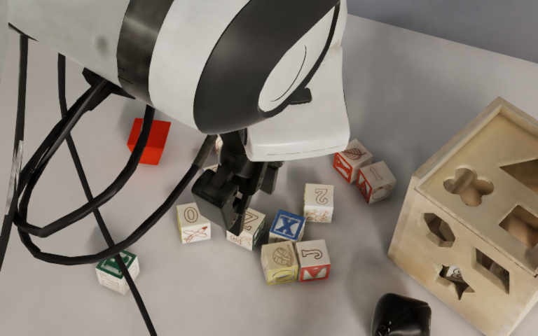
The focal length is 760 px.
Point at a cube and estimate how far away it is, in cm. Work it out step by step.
Position in the image: (193, 220)
Opposite edges: (190, 203), (197, 241)
Span in pixels = sqrt((197 - 190)^2 + (241 - 203)^2) = 39 px
Actual span ≈ 4.1 cm
Depth = focal length * actual span / span in pixels = 760 * 4.1 / 39 = 79.9 cm
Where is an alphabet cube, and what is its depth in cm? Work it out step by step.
Position in the image: (274, 256)
Opposite edges: (276, 242), (283, 283)
Span in pixels = sqrt((283 - 276)^2 + (283 - 242)^2) = 42 px
Actual span ≈ 4.3 cm
Depth = focal length * actual span / span in pixels = 760 * 4.3 / 42 = 77.8 cm
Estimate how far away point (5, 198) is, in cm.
81.8
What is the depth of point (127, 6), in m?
0.350
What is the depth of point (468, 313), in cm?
74.1
